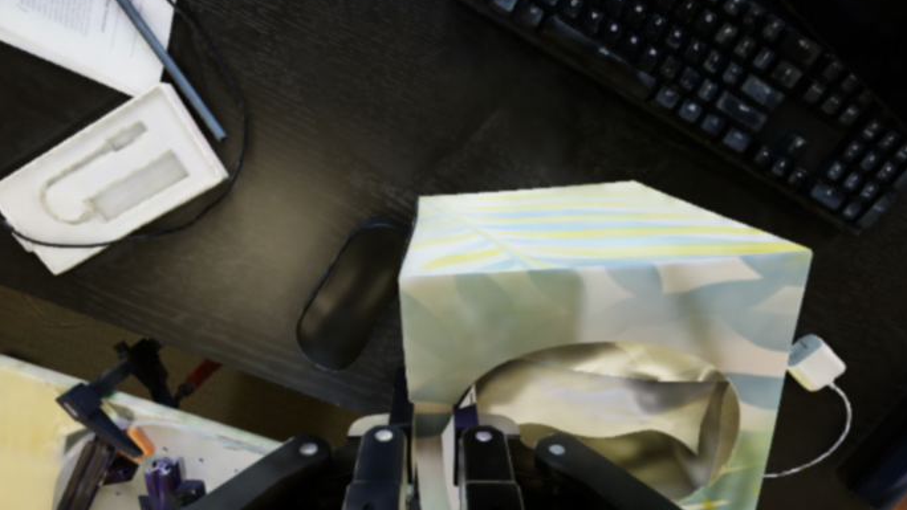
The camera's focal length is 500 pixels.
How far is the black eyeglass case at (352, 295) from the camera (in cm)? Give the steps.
Real size: about 16.8 cm
Opposite edges: (311, 362), (400, 220)
Size in the image = sqrt((400 - 311)^2 + (362 - 220)^2) = 168 px
Depth = focal length * real size / size in the image = 500 * 16.8 / 168 = 50.0 cm
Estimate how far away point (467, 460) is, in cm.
12.4
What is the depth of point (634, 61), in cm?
41.9
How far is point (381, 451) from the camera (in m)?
0.127
